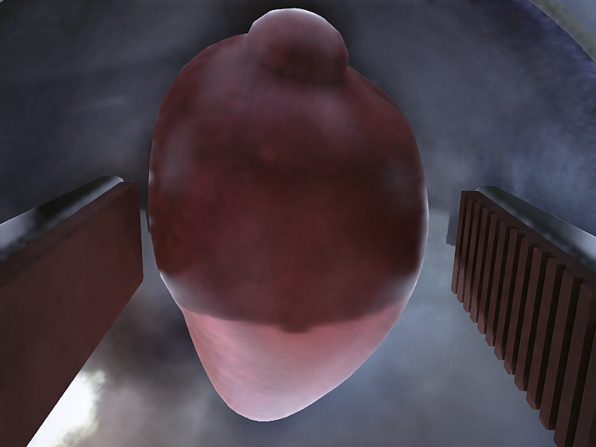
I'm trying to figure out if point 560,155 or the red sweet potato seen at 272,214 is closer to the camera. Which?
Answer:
The red sweet potato seen at 272,214
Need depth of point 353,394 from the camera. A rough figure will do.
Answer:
14cm
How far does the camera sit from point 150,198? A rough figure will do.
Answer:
9cm
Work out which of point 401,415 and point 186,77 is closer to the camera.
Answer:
Point 186,77
